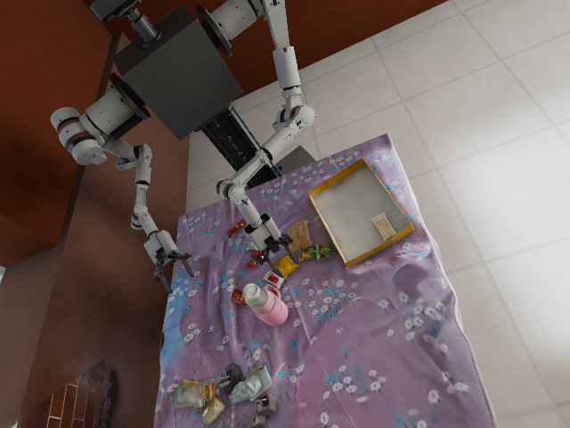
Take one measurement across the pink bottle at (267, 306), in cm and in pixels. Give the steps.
Real size ~ 8.6 cm
Endpoints: (257, 316), (280, 296)
Size in pixels = sqrt((280 - 257)**2 + (316 - 296)**2) = 30 px
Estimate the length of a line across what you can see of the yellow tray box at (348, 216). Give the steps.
Real size ~ 23.0 cm
Endpoints: (327, 230), (389, 193)
Size in pixels = sqrt((389 - 327)**2 + (230 - 193)**2) = 72 px
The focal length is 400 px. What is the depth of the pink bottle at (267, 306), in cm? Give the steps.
Distance from the camera = focal length * real size / size in pixels = 400 * 8.6 / 30 = 114.7 cm
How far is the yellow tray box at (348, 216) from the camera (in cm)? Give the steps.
Distance from the camera = focal length * real size / size in pixels = 400 * 23.0 / 72 = 127.8 cm
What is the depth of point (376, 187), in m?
1.29
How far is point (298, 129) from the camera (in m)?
1.20
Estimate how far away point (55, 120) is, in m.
1.21
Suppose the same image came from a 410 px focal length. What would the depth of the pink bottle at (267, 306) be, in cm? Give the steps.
Distance from the camera = focal length * real size / size in pixels = 410 * 8.6 / 30 = 117.5 cm
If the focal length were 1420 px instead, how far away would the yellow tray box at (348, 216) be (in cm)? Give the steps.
Distance from the camera = focal length * real size / size in pixels = 1420 * 23.0 / 72 = 453.6 cm
